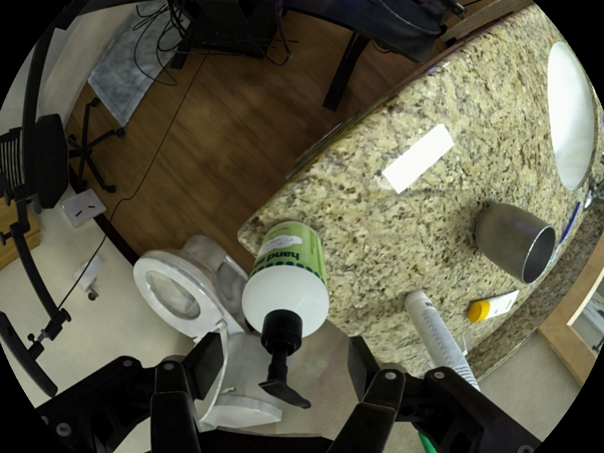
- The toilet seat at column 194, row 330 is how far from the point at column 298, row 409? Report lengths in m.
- The distance is about 0.578 m.
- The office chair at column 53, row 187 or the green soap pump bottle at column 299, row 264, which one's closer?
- The nearer one is the green soap pump bottle.
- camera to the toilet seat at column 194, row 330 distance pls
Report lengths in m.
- 0.869 m, roughly.
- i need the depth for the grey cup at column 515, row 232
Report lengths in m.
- Depth: 0.174 m.
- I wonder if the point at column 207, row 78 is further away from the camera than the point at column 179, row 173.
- No.
